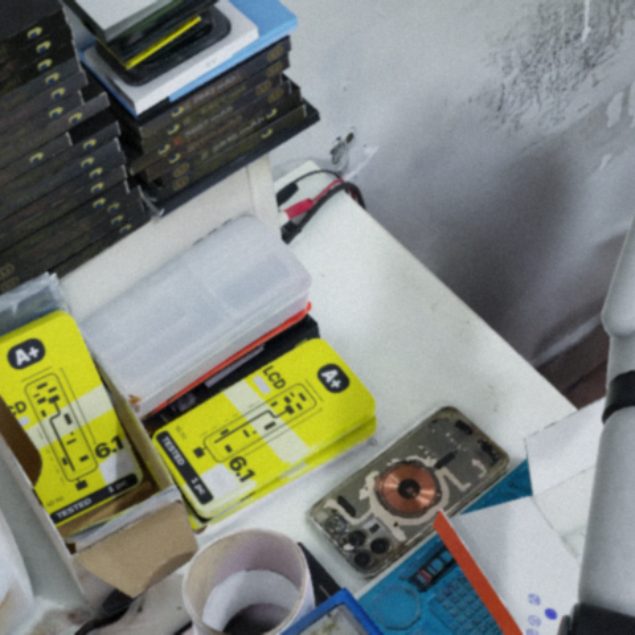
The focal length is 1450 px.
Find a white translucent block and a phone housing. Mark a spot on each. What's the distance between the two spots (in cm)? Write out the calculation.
White translucent block: pixel (200, 286), depth: about 121.2 cm
Phone housing: pixel (420, 466), depth: about 118.9 cm
Gap across the image: about 23.4 cm
Depth gap = 121.2 - 118.9 = 2.3 cm
Straight-line distance = sqrt(gap across the image^2 + depth gap^2) = sqrt(23.4^2 + 2.3^2) = 23.5 cm
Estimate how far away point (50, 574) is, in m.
1.173
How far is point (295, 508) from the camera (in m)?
1.185
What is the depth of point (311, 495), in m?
1.191
